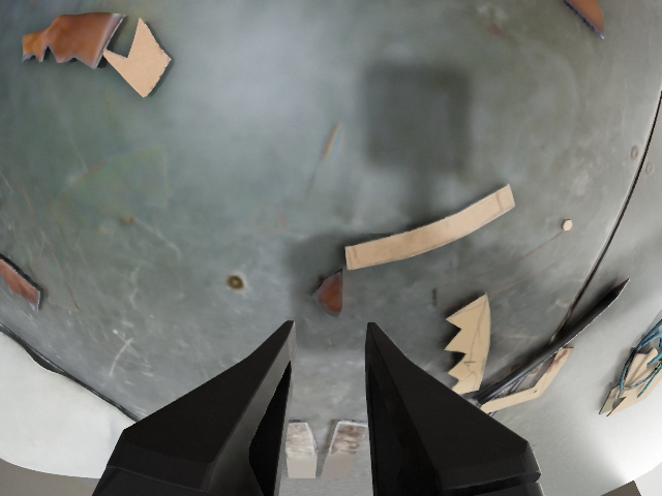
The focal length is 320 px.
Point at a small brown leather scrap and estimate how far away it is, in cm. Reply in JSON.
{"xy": [71, 43], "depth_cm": 9.7}
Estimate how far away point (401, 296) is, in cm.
16.4
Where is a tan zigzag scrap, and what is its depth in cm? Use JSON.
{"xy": [479, 341], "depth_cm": 17.6}
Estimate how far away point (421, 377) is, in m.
0.068
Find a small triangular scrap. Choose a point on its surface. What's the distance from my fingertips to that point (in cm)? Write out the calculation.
Where the fingertips would meet: at (330, 334), depth ≈ 11.5 cm
Small triangular scrap: at (326, 292), depth ≈ 16.0 cm
Forward = object depth − fingertip depth = 16.0 − 11.5 = 4.5 cm
Right of the fingertips ≈ -0.2 cm
Down from the fingertips ≈ -0.9 cm
Distance = √(forward² + right² + down²) = √(4.5² + (-0.2)² + (-0.9)²) = 4.6 cm
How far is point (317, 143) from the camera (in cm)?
12.9
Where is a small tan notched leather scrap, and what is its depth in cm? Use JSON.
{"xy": [145, 48], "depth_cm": 10.3}
